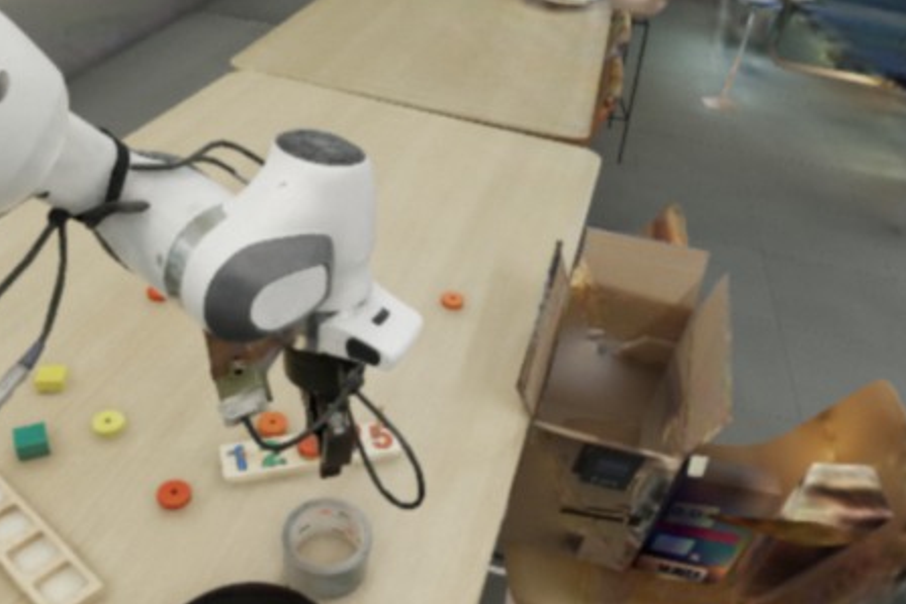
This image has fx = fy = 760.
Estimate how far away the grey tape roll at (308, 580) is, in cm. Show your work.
Real size ≈ 10.6 cm
Opposite edges: (326, 496), (326, 599)
Size in the image = 599 - 496 = 103 px
Depth = focal length · real size / size in the image = 760 · 10.6 / 103 = 78.2 cm
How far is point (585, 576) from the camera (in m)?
1.146
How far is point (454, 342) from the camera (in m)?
1.134
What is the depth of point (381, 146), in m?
1.619
